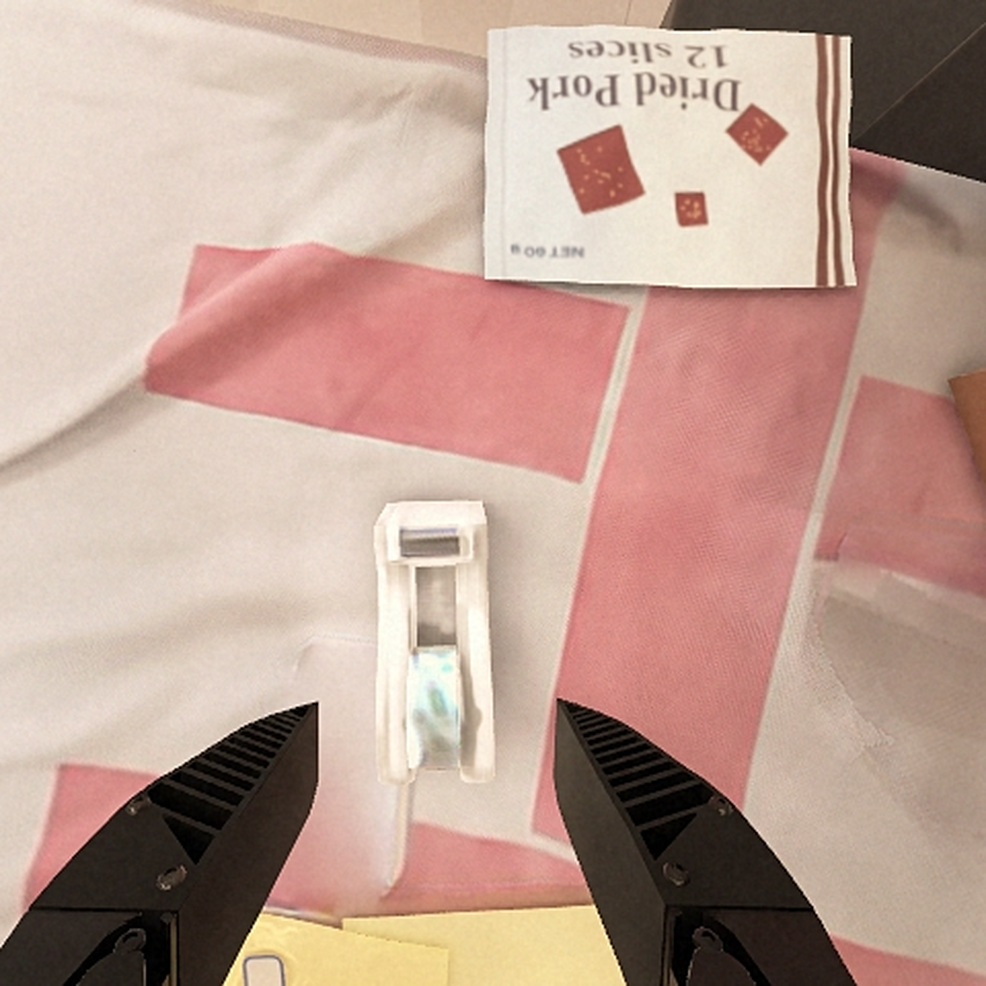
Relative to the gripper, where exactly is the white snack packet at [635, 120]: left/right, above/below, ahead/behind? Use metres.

The fingertips will meet the white snack packet after a gripper-frame move of 0.087m to the right, 0.234m up and 0.089m forward.

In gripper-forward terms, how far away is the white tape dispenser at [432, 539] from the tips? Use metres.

The approach-axis offset between the TCP and the white tape dispenser is 0.036m.

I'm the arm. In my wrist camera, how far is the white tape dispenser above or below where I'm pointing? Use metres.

In the end effector's frame, the white tape dispenser's up/down displacement from the approach line is 0.051m up.

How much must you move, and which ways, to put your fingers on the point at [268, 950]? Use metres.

The displacement from the fingertips to the point at [268, 950] in the end-effector frame is 0.084m to the left, 0.152m down and 0.074m forward.

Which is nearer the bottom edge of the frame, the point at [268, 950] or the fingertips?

The point at [268, 950] is closer to the bottom edge than the fingertips.

